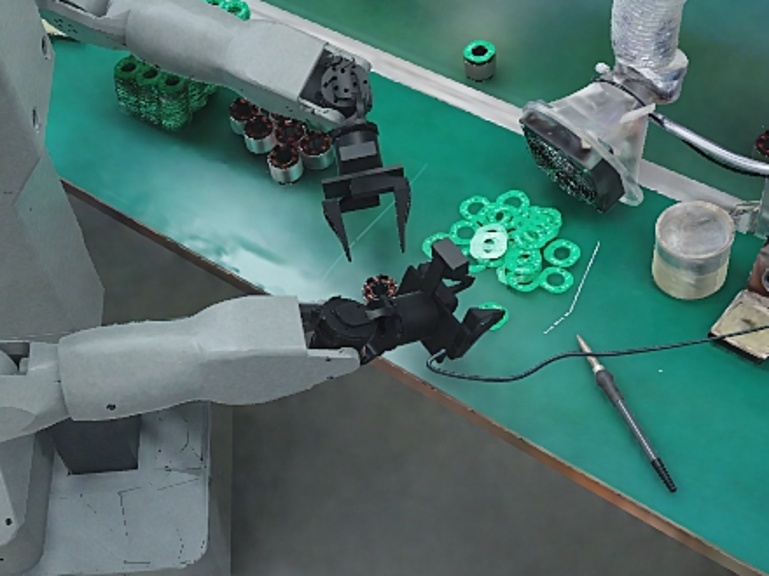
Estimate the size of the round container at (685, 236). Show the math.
Physical span: about 11.7 cm
Opposite edges: (689, 298), (698, 200)
Span in pixels = sqrt((698 - 689)^2 + (298 - 200)^2) = 98 px
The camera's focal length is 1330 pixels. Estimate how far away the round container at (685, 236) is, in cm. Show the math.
Distance = focal length * physical span / span in pixels = 1330 * 11.7 / 98 = 158.8 cm
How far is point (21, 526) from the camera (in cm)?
207.8
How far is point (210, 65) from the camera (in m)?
1.741
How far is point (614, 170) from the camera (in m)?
1.619
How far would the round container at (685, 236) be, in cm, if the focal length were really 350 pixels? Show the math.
Distance = focal length * physical span / span in pixels = 350 * 11.7 / 98 = 41.8 cm
